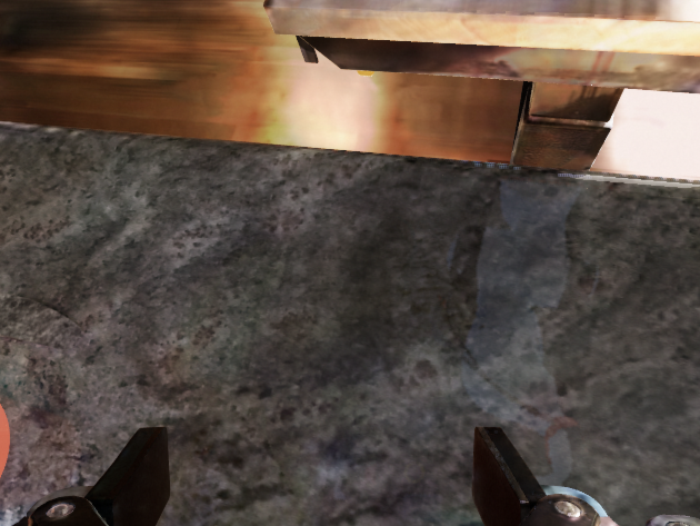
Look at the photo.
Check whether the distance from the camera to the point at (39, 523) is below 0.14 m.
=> yes
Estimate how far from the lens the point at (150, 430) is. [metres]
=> 0.15
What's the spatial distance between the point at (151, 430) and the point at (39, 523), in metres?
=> 0.04
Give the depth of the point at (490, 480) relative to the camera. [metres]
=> 0.14
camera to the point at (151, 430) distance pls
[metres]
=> 0.15
